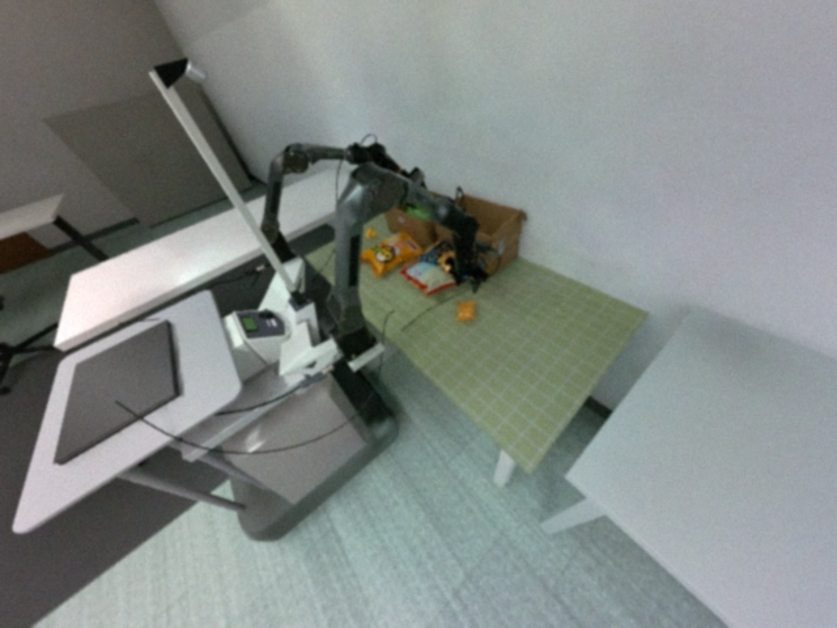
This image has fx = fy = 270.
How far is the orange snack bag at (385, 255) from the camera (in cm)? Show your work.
Real size ≈ 21.0 cm
Opposite edges: (370, 264), (414, 240)
Size in the image = sqrt((414 - 370)^2 + (264 - 240)^2) = 50 px
Depth = focal length * real size / size in the image = 270 * 21.0 / 50 = 113.4 cm
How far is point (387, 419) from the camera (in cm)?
116.6
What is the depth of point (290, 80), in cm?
166.1
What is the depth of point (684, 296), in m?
0.72
